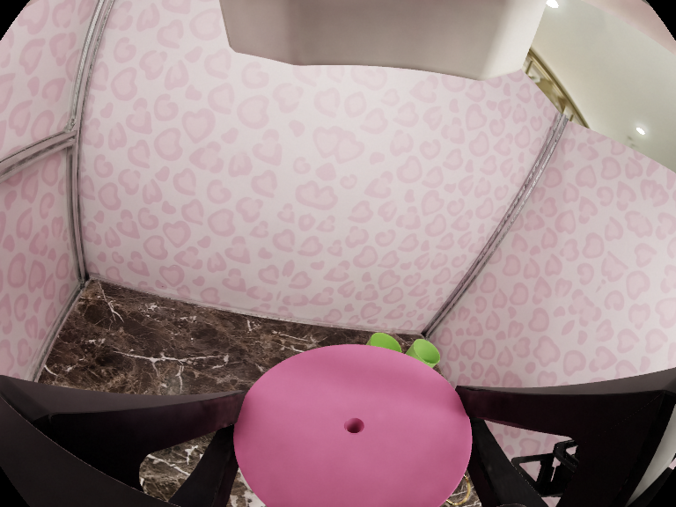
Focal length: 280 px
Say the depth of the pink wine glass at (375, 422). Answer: 3.0 inches
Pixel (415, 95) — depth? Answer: 21.4 inches
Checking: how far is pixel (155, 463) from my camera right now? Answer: 12.1 inches
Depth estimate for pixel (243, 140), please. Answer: 20.5 inches
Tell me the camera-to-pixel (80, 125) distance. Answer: 14.3 inches
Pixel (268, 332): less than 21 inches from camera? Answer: no
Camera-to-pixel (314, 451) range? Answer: 2.6 inches
